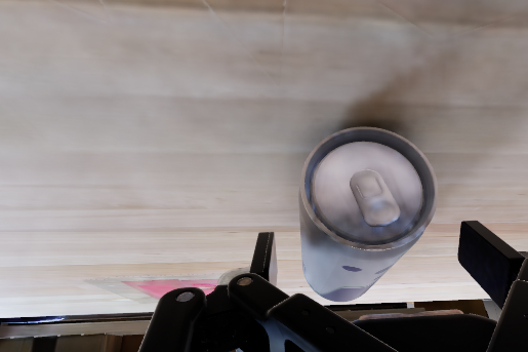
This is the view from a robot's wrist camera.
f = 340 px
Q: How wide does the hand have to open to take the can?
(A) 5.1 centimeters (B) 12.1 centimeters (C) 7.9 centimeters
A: (A)
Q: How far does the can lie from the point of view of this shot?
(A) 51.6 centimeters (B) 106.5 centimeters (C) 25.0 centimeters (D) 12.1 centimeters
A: (D)
